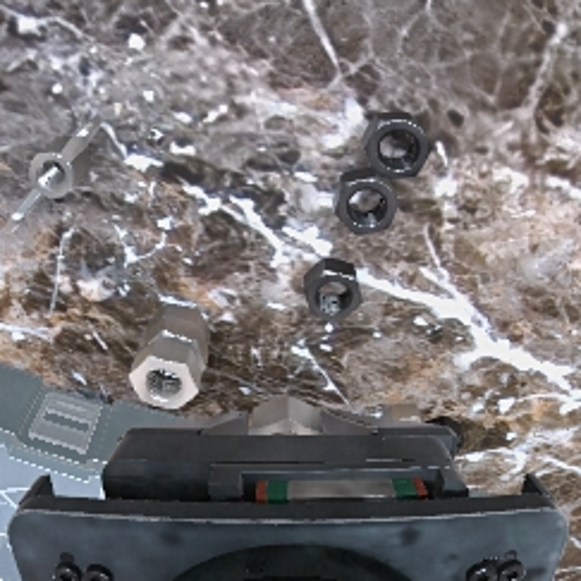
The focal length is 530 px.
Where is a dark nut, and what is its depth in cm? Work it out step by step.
Location: (333, 304)
Edges: (333, 258), (333, 320)
Size in the image = 320 - 258 = 62 px
Physical size ~ 2.4 cm
Depth = focal length * physical size / size in the image = 530 * 2.4 / 62 = 20.5 cm
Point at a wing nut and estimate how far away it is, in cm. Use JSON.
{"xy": [60, 151], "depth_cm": 15.9}
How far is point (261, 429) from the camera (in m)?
0.174
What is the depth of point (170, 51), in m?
0.151
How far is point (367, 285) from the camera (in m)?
0.208
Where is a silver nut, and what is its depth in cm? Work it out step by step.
Location: (154, 386)
Edges: (134, 363), (198, 384)
Size in the image = sqrt((198 - 134)**2 + (384 - 363)**2) = 67 px
Physical size ~ 2.5 cm
Depth = focal length * physical size / size in the image = 530 * 2.5 / 67 = 19.8 cm
